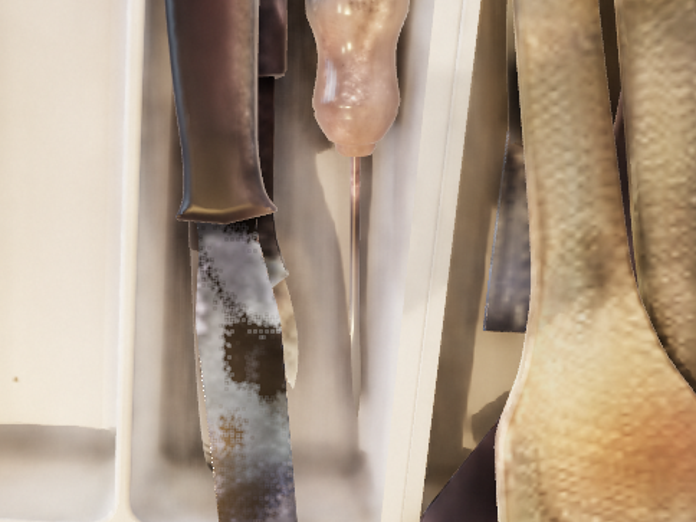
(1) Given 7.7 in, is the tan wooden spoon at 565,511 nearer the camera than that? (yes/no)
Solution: no
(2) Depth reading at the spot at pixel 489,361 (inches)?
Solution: about 11.9 in
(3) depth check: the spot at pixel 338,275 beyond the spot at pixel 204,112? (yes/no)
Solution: yes
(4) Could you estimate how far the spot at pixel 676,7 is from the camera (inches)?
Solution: about 10.0 in
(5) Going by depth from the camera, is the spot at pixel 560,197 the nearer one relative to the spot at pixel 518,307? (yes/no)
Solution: yes
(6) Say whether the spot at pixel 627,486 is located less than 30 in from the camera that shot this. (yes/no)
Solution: yes
